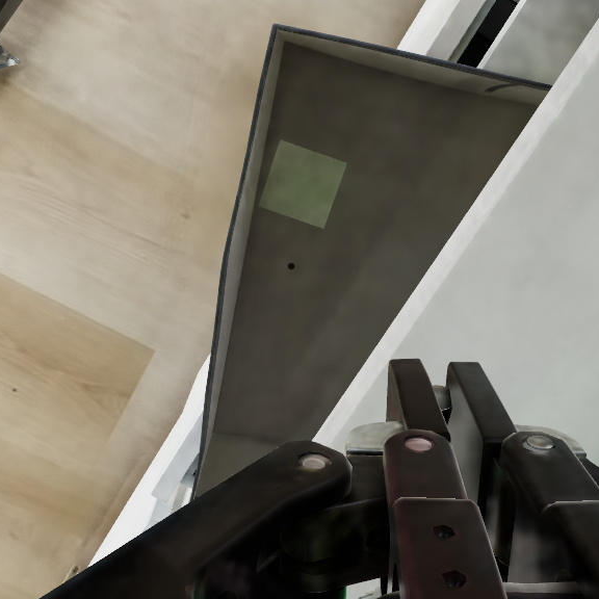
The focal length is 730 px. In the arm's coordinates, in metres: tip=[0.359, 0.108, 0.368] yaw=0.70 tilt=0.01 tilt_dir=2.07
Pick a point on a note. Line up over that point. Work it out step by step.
Note: pixel (303, 175)
Where the gripper would land: (352, 175)
Offset right in the picture ≈ -0.035 m
Offset up in the picture ≈ -0.001 m
Picture right, in the arm's axes = (cos(yaw), sin(yaw)) = (cos(0.70), sin(0.70)) = (0.765, 0.644)
Picture up, in the arm's axes = (-sin(yaw), cos(yaw)) = (-0.644, 0.765)
Move = offset right × picture right + offset up × picture up = -0.035 × (0.765, 0.644) + (-0.001) × (-0.644, 0.765) = (-0.026, -0.023) m
Target = tip + move = (0.359, 0.108) + (-0.026, -0.023) = (0.333, 0.085) m
Distance to move = √((-0.026)² + (-0.023)²) = 0.035 m
Already lined up (within 0.02 m)? 0.035 ≥ 0.02, so no
